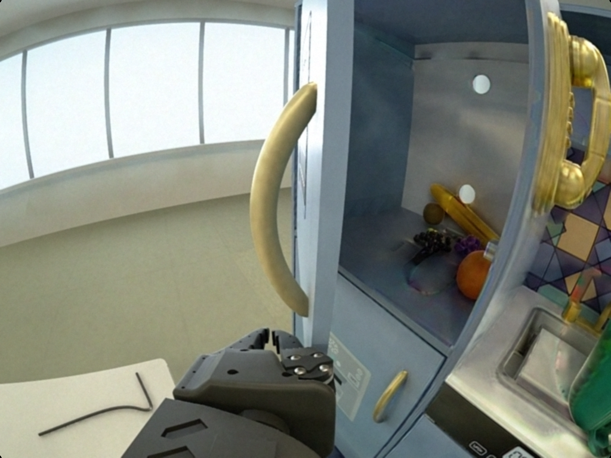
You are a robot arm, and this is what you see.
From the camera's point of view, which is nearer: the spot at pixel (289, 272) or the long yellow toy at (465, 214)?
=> The spot at pixel (289, 272).
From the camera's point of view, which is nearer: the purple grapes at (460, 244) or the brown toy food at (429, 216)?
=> The purple grapes.
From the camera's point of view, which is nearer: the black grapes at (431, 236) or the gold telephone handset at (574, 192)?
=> The gold telephone handset.
